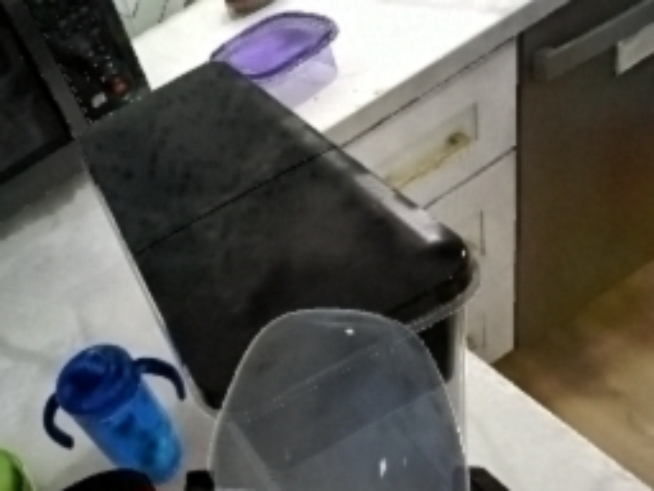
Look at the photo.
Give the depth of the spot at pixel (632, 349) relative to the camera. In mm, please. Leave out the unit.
1609

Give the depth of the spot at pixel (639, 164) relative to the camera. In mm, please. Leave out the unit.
1397

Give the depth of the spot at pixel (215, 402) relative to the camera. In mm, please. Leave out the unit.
242

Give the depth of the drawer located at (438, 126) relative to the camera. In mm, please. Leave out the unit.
998

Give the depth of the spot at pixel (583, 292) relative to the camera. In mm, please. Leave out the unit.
1548

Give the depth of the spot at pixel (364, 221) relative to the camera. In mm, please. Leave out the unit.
296

